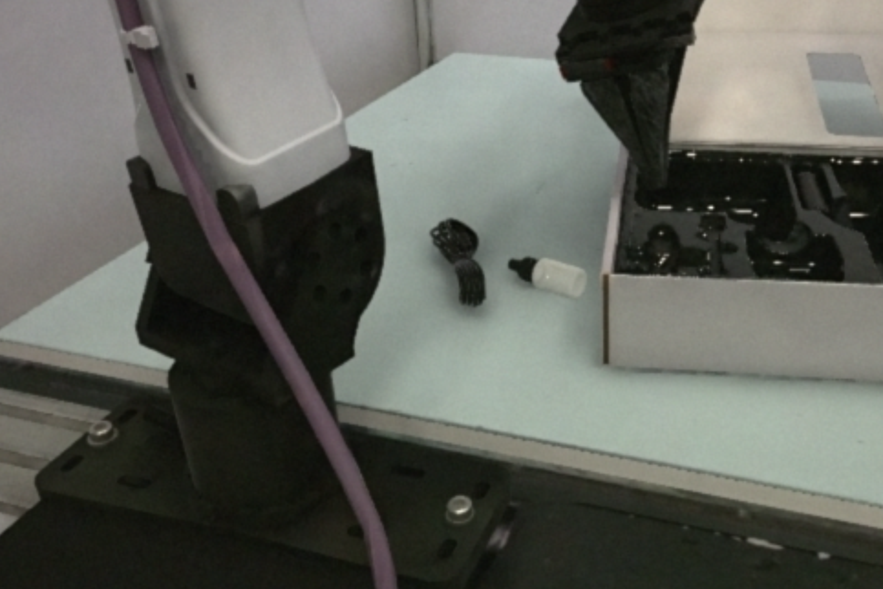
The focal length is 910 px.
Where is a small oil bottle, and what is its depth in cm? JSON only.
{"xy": [567, 286], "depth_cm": 57.3}
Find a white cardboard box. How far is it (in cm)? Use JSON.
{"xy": [794, 68], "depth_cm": 76.5}
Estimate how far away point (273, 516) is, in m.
0.365
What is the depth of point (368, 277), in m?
0.358
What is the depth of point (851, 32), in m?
0.822
